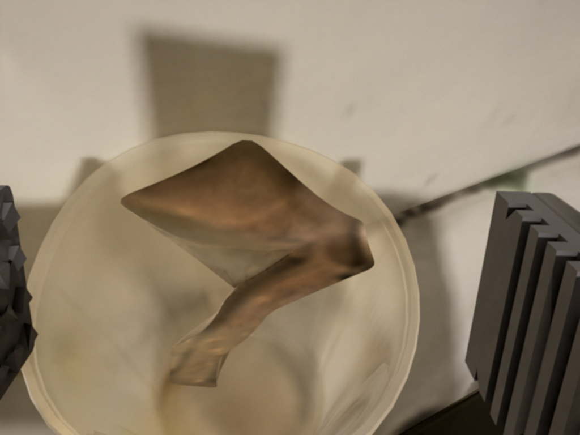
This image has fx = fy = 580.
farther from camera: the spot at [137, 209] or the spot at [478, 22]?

spot at [478, 22]

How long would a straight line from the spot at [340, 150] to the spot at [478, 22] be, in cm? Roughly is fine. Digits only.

5

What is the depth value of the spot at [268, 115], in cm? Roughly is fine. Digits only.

14

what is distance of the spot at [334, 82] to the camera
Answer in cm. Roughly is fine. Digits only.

14

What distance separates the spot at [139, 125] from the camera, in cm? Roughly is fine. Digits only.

12

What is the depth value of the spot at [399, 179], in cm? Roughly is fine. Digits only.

19

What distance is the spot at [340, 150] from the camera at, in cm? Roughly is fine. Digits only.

16

